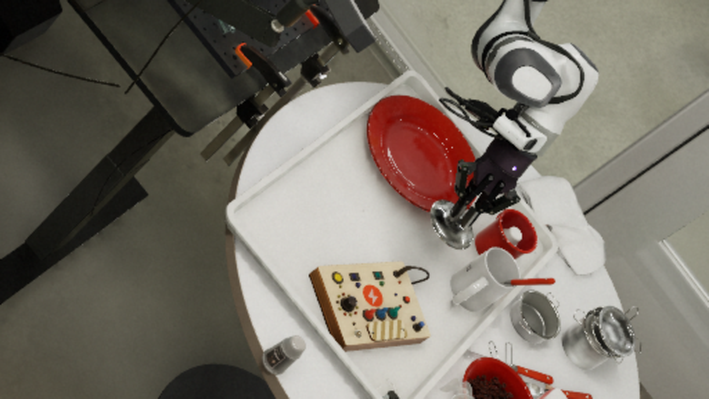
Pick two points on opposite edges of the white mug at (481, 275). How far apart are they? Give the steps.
Actual size: about 8.0 cm
Opposite edges: (471, 261), (497, 299)
Size in the image = sqrt((497 - 471)^2 + (299 - 261)^2) = 46 px
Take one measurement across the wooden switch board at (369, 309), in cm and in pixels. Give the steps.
Actual size: about 15.1 cm
Opposite edges: (365, 263), (374, 348)
Size in the image = sqrt((374 - 365)^2 + (348 - 263)^2) = 85 px
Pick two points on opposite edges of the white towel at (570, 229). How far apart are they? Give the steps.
Actual size: about 21.4 cm
Opposite edges: (538, 177), (596, 270)
Size in the image = sqrt((596 - 538)^2 + (270 - 177)^2) = 110 px
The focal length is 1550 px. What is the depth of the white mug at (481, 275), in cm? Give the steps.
Distance from the camera = focal length * actual size / size in the image = 1550 * 8.0 / 46 = 269.6 cm
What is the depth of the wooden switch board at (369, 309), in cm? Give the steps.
Distance from the camera = focal length * actual size / size in the image = 1550 * 15.1 / 85 = 275.4 cm
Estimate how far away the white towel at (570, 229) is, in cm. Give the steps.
Distance from the camera = focal length * actual size / size in the image = 1550 * 21.4 / 110 = 301.5 cm
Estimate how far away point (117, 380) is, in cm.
315.4
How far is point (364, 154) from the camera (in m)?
2.80
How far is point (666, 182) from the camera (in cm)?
385.3
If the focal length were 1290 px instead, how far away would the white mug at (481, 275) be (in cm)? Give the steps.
Distance from the camera = focal length * actual size / size in the image = 1290 * 8.0 / 46 = 224.3 cm
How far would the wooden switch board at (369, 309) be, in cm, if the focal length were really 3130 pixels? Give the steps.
Distance from the camera = focal length * actual size / size in the image = 3130 * 15.1 / 85 = 556.0 cm
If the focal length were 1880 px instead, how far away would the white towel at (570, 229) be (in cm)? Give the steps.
Distance from the camera = focal length * actual size / size in the image = 1880 * 21.4 / 110 = 365.7 cm
